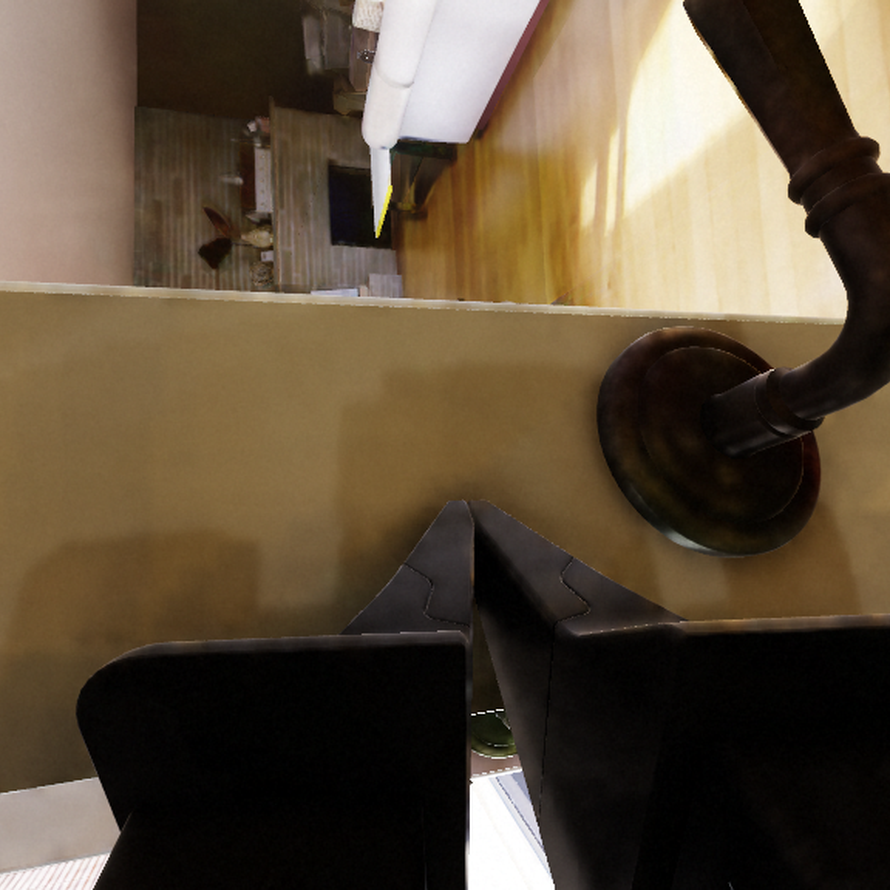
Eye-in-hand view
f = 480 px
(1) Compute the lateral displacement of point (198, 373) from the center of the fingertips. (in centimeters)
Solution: 6.2 cm left.
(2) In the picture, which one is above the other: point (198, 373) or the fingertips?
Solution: Point (198, 373) appears above the fingertips in the picture.
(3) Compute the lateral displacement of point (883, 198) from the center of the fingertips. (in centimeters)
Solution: 7.8 cm right.
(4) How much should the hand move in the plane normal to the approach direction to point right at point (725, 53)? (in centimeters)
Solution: It's 6.1 cm right and 10.0 cm up in the gripper's frame.
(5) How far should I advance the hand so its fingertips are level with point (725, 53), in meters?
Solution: 0.040 m or so.
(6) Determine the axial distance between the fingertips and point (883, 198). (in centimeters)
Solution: 0.5 cm along the approach axis.
